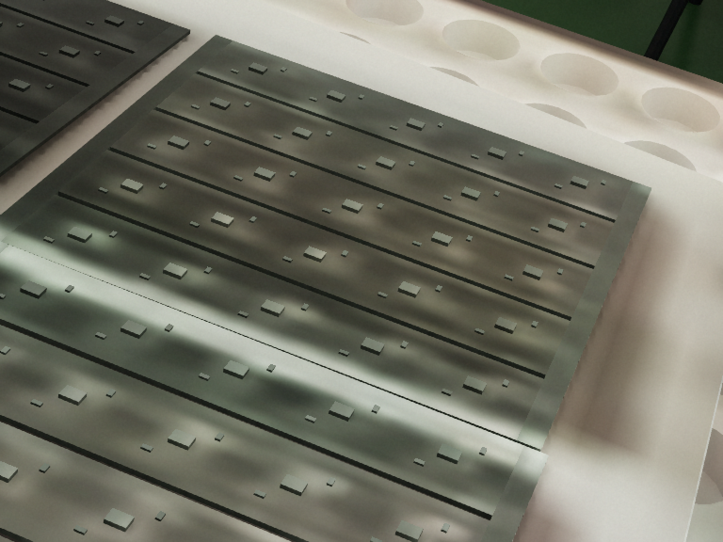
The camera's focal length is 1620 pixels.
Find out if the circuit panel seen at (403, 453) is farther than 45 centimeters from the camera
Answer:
No
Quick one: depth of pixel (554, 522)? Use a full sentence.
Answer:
As far as I can tell, pixel (554, 522) is 28.5 centimeters from the camera.
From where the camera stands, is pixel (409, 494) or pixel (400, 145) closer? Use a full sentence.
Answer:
Of pixel (409, 494) and pixel (400, 145), the shallower in depth is pixel (409, 494).
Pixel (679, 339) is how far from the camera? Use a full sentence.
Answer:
The camera is separated from pixel (679, 339) by 34.4 centimeters.
